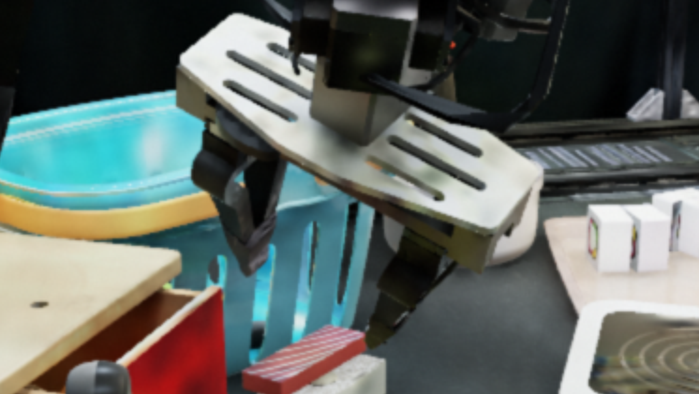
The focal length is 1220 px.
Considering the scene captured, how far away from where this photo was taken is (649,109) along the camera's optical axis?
1.20 m

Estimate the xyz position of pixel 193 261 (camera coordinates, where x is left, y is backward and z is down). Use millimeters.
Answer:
(79, -612, 33)

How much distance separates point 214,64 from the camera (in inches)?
19.77

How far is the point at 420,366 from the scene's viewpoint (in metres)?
0.69

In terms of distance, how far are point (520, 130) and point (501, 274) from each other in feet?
1.23

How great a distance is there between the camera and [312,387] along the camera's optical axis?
1.997 feet

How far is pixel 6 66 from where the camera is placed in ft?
1.21

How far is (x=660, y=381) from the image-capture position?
582mm

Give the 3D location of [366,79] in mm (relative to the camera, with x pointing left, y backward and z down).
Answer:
(-6, -428, -41)

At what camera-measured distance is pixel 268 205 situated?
0.56 m

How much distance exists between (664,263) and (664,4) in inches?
17.31

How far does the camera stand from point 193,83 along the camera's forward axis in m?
0.50

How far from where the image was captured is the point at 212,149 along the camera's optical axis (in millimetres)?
521

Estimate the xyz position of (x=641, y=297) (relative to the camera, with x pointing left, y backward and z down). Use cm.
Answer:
(-18.6, -78.2, 6.4)

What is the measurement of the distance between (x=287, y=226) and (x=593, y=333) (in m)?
0.17

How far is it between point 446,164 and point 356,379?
17.7 centimetres
